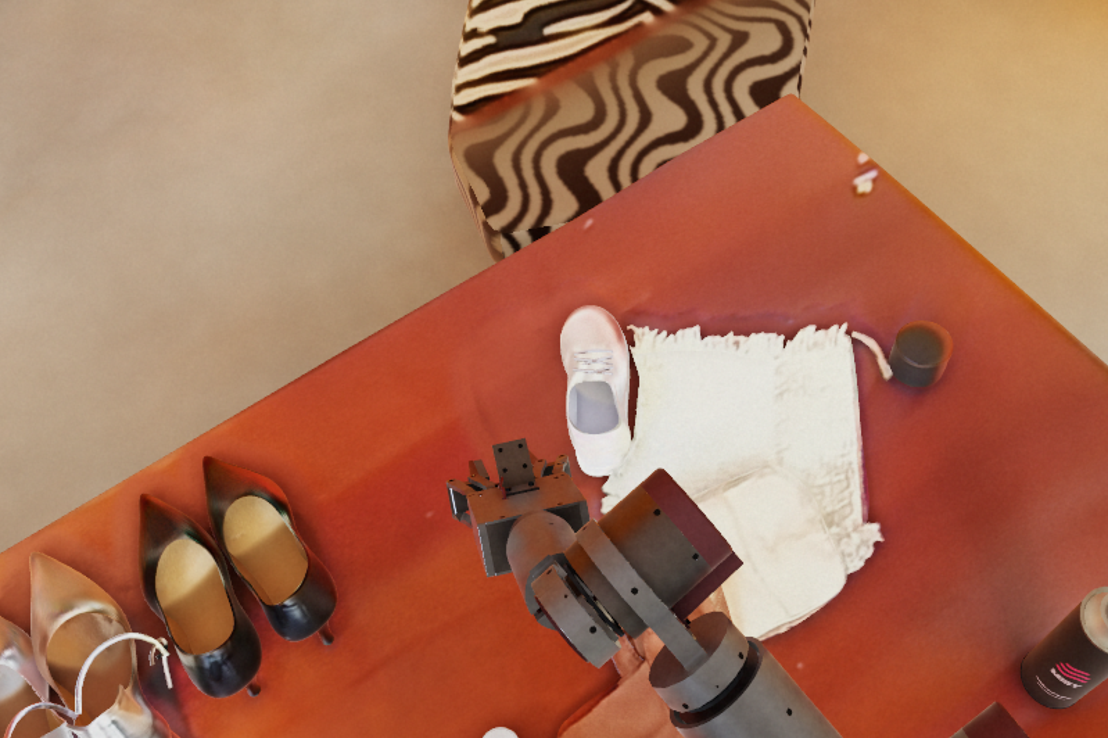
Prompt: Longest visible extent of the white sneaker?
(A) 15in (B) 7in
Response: B

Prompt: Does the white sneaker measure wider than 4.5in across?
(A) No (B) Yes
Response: A

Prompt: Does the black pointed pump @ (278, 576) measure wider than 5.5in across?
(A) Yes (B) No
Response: B

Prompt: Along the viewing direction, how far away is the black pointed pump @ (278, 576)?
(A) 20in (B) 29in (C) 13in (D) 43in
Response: D

